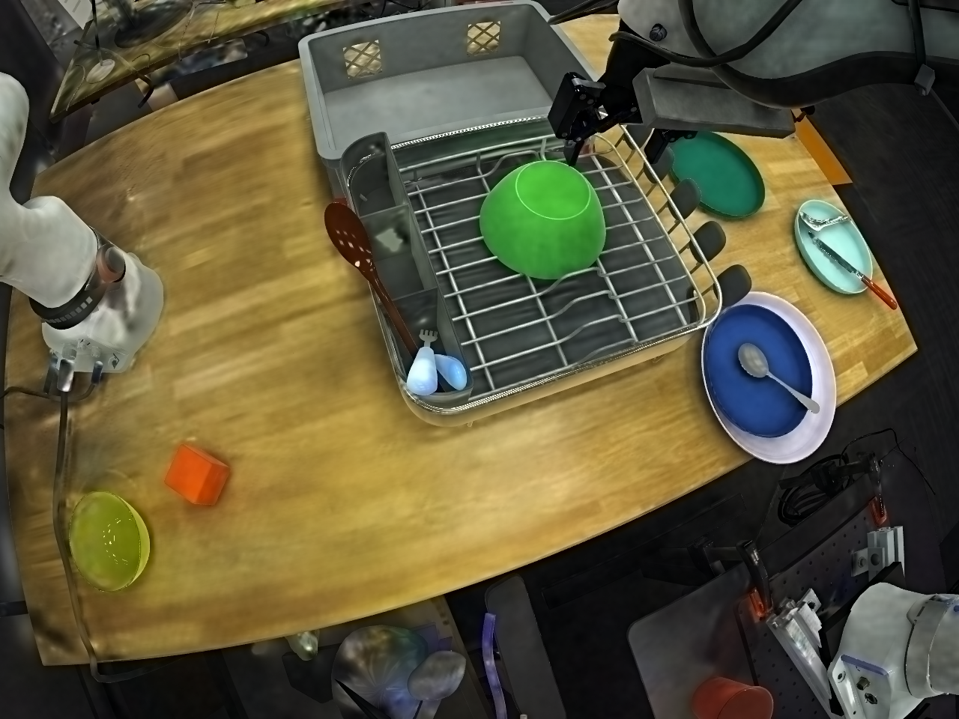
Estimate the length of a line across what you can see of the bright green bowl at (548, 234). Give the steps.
Physical span ≈ 14.1 cm
Opposite edges: (485, 242), (599, 200)
Span in pixels = √((599 − 485)² + (242 − 200)²) = 121 px
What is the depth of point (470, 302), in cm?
53.8
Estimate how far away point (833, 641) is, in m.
0.39
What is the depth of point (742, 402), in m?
0.56
